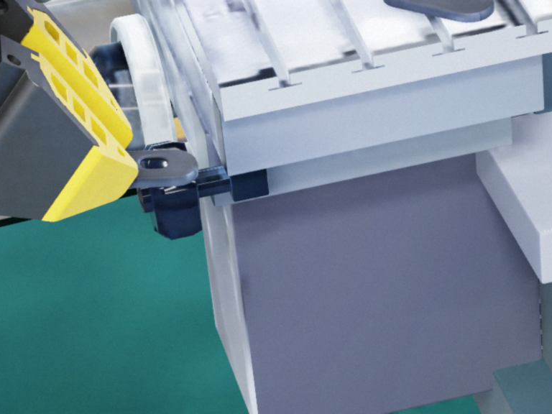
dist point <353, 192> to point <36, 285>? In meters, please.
1.40 m.
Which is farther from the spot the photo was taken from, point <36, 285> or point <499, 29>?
Point <36, 285>.
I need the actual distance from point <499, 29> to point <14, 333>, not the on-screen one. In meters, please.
1.52 m.
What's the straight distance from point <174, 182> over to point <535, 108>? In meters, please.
0.20 m.
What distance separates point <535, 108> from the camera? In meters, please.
1.11 m.
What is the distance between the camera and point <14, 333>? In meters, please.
2.53 m.
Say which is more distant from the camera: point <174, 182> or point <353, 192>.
Point <353, 192>.
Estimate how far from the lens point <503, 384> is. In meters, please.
1.29 m.
